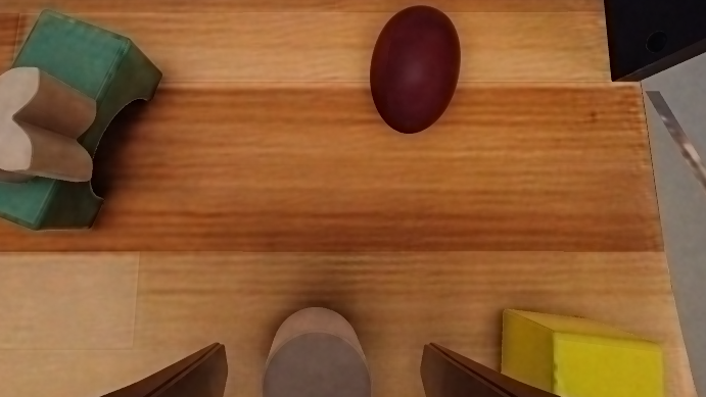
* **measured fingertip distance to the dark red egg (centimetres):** 10
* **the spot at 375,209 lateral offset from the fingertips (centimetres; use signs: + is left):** -2
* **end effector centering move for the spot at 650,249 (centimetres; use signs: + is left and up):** [-11, +1]
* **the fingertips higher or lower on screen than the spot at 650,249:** lower
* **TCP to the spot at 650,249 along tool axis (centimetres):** 4
